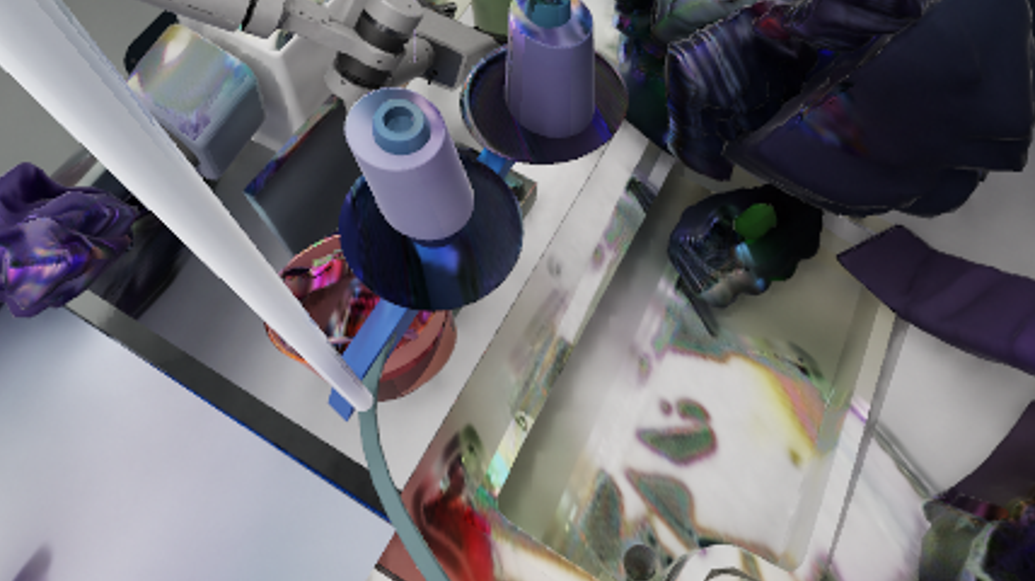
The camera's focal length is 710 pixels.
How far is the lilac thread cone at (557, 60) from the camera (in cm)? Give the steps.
Real size ≈ 6.8 cm
Endpoints: (505, 60), (594, 60)
Apparent size = 594 - 505 = 89 px
Distance = focal length × real size / apparent size = 710 × 6.8 / 89 = 54.2 cm
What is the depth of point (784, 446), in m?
0.894
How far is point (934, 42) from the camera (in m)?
0.618
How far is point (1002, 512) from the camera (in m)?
0.713
